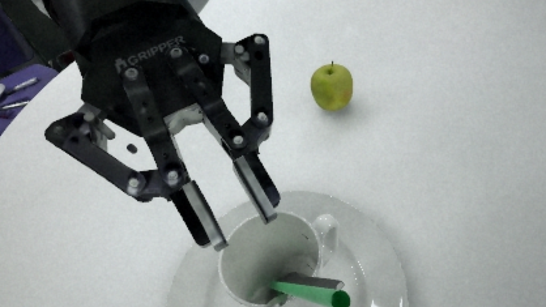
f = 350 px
For the green straw near (307, 293) versus the point at (493, 205), closer to the camera is the green straw near (307, 293).
From the lens, the point at (62, 274) is about 486 millimeters away.
The point at (268, 55) is at a depth of 207 millimeters.
The Euclidean distance from the green straw near (307, 293) to the point at (1, 178) measures 714 millimeters.
Given the point at (1, 178) and the point at (170, 243), the farther one from the lens is the point at (1, 178).
The point at (362, 42) is at a depth of 702 millimeters.
A straight line from the point at (170, 243) to the point at (42, 288) would be 178 millimeters long.
Straight-line distance, the point at (362, 42) to the point at (62, 274): 637 millimeters.
